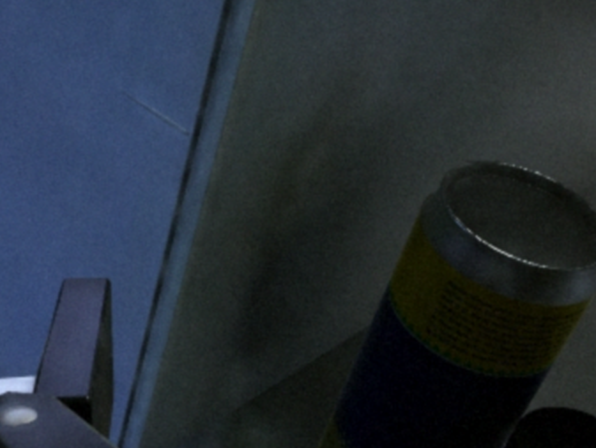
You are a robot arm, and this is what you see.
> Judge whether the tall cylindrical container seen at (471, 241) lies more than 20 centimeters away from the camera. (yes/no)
yes
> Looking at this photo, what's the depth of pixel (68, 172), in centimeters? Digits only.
34.9
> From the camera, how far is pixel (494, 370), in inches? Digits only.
12.4
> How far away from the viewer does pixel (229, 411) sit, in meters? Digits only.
0.419
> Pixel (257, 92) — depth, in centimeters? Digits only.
29.9
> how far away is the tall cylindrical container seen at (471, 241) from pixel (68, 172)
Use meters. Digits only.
0.137
